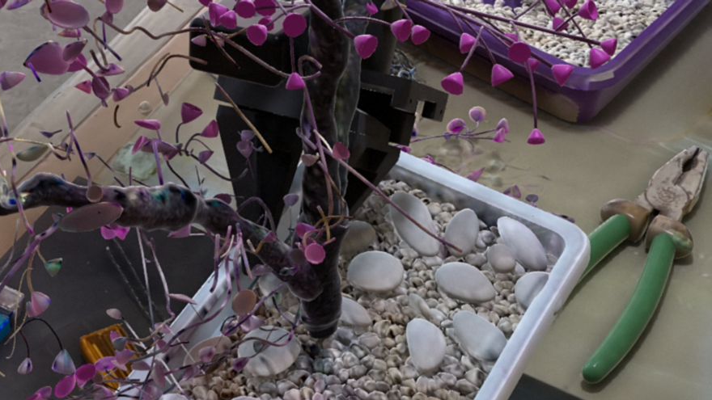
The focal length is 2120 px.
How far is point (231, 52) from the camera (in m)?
0.86
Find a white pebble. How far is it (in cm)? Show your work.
Pixel: (464, 284)
Opposite edges: (435, 276), (493, 288)
Span in pixels = √((493 - 435)² + (288 - 276)²) = 59 px
Physical span ≈ 2.7 cm
Distance = focal length · physical span / span in pixels = 2120 · 2.7 / 59 = 97.0 cm
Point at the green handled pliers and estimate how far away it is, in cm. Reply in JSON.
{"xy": [671, 243], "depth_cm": 114.5}
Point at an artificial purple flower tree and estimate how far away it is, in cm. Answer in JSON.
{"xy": [336, 85], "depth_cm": 87.2}
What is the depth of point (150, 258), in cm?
114.4
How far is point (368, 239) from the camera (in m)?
0.99
